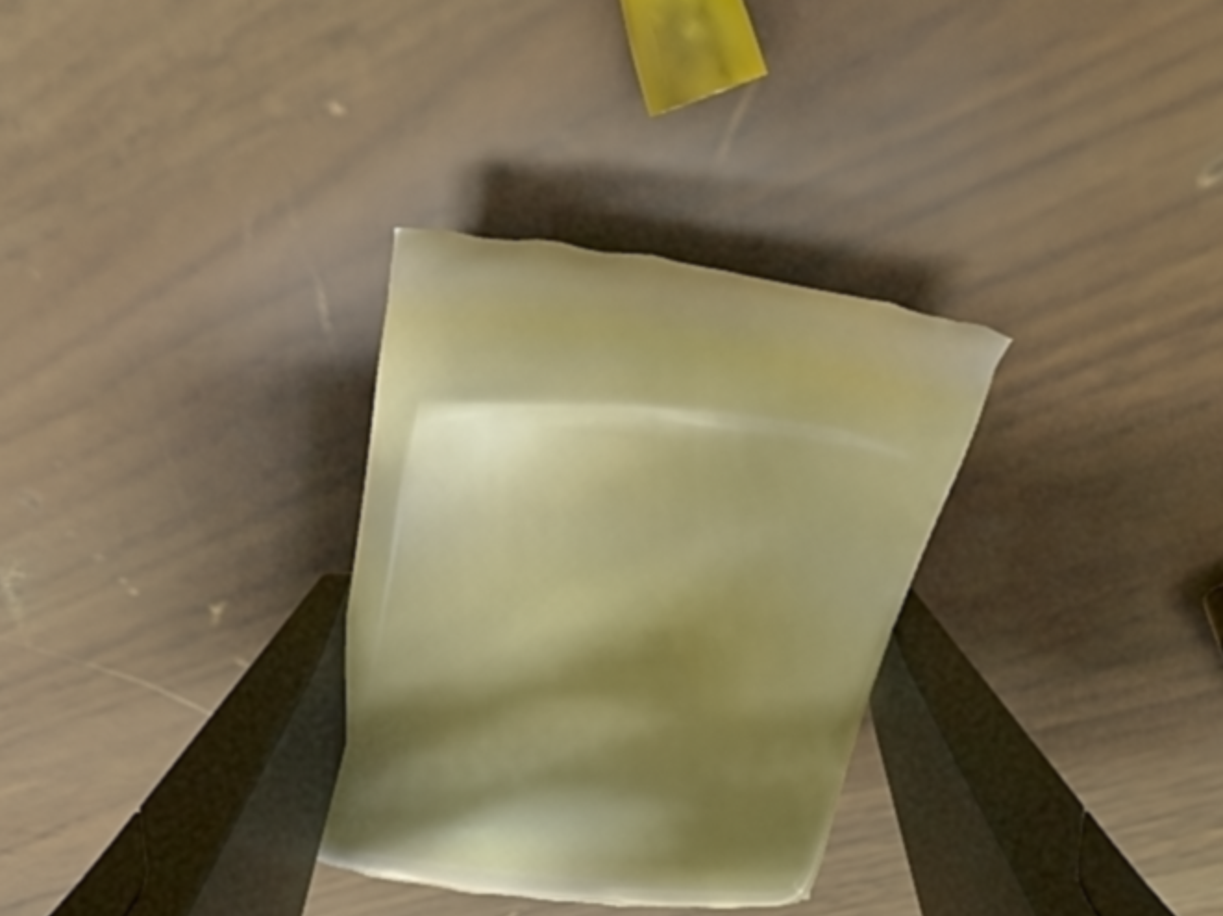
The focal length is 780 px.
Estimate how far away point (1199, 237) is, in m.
0.107
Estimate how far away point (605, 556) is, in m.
0.097
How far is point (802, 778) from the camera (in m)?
0.104
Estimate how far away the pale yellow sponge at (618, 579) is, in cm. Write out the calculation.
Real size ≈ 6.8 cm
Opposite edges: (357, 547), (897, 615)
Apparent size = √((897 − 357)² + (615 − 547)²) = 544 px
Depth = focal length × real size ÷ apparent size = 780 × 6.8 ÷ 544 = 9.8 cm
